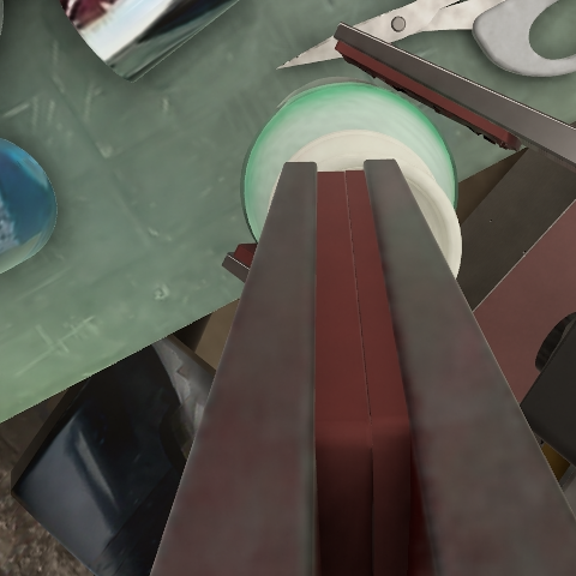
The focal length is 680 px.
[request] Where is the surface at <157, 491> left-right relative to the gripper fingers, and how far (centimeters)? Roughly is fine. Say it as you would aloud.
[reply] Left by eleven centimetres.
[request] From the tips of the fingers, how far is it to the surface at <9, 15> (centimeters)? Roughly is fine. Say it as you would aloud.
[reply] Twenty-four centimetres.
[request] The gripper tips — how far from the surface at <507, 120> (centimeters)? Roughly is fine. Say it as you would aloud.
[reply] Seven centimetres.
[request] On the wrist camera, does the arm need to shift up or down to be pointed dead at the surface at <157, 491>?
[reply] Down.
